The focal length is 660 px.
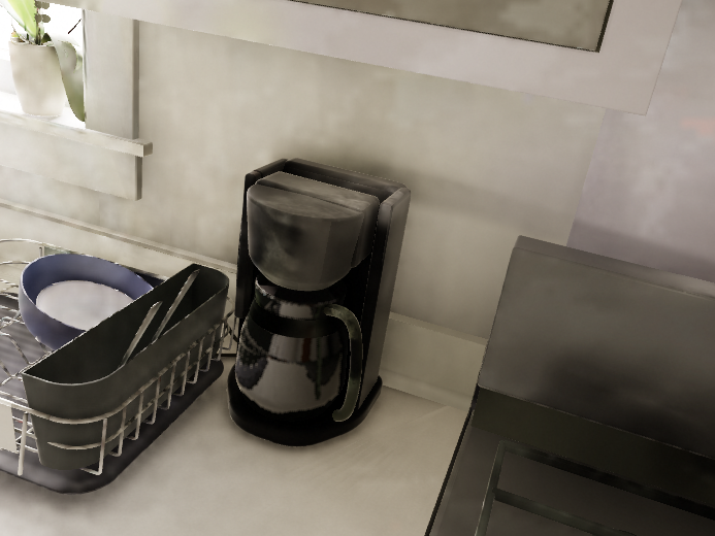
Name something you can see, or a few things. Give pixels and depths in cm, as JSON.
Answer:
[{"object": "potted orchid", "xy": [49, 75], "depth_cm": 100.8}, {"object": "coffee maker", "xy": [303, 361], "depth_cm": 75.6}]

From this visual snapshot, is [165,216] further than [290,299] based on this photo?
Yes

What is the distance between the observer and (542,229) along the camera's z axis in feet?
2.767

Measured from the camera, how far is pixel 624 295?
2.463 feet

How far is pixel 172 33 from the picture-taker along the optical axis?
926mm

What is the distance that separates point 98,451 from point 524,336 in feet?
1.609

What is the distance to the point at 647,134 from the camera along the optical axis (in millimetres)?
766

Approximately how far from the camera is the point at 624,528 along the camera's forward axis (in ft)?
2.442

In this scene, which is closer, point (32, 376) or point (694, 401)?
point (32, 376)

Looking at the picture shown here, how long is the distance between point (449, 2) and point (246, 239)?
40.6cm

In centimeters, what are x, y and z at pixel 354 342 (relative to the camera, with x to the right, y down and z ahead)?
(-0.3, 8.2, 72.3)

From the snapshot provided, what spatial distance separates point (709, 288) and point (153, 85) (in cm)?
78.4

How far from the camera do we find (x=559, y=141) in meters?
0.801

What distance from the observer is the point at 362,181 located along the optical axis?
809 millimetres

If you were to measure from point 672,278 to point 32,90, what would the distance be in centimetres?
93.8

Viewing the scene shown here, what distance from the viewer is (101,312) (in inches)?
34.61

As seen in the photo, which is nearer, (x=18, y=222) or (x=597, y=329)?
(x=597, y=329)

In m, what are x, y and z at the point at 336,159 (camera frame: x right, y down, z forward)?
(-0.028, -0.149, 0.906)
